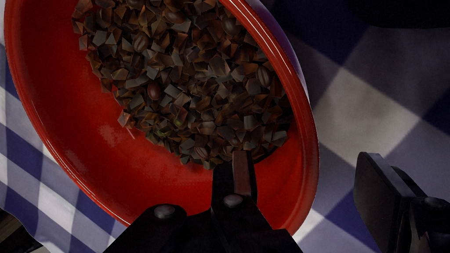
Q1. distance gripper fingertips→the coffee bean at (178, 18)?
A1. 8.8 centimetres

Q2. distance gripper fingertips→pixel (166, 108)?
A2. 9.8 centimetres

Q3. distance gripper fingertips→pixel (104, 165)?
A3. 13.5 centimetres

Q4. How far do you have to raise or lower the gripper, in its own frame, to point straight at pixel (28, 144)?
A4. down: 6.7 centimetres

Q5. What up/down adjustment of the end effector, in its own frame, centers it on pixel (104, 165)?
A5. down: 3.6 centimetres

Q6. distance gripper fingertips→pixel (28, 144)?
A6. 28.4 centimetres

